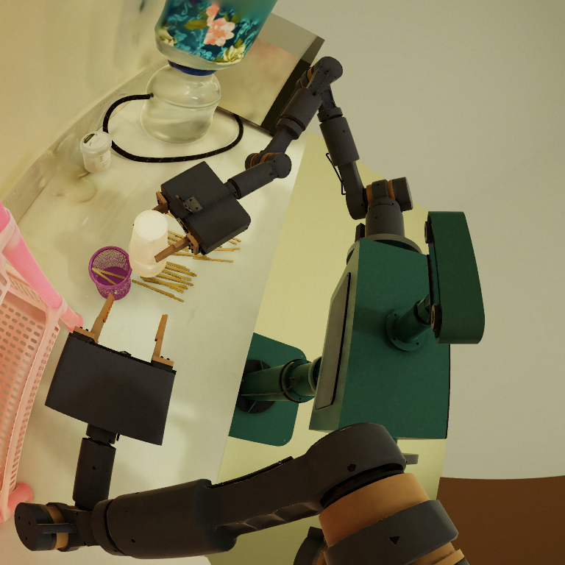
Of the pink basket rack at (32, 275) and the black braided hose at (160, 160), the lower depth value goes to the pink basket rack.
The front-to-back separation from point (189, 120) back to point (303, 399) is 12.4 centimetres.
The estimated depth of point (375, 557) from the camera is 8.0 centimetres.
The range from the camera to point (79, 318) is 48.1 centimetres.
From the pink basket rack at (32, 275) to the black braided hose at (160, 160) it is 57.6 centimetres.
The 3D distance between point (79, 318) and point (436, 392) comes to 66.8 centimetres.
